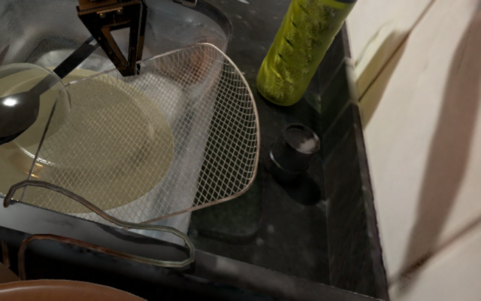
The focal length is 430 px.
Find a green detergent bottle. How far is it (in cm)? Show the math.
Location: (281, 70)
Endpoints: (278, 30), (323, 56)
Apparent size = √((323 - 278)² + (56 - 30)²) = 52 px
Physical size ≈ 5.5 cm
Depth = focal length · physical size / apparent size = 430 · 5.5 / 52 = 45.5 cm
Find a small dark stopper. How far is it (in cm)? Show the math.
Location: (301, 138)
Endpoints: (275, 177), (308, 128)
Apparent size = √((308 - 275)² + (177 - 128)²) = 59 px
Physical size ≈ 5.7 cm
Depth = focal length · physical size / apparent size = 430 · 5.7 / 59 = 41.5 cm
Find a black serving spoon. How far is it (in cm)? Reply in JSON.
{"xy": [68, 66], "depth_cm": 53.8}
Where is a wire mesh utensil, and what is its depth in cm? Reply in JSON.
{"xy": [216, 48], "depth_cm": 50.1}
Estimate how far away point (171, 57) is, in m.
0.654
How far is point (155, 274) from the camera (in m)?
0.202
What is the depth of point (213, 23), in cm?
61.1
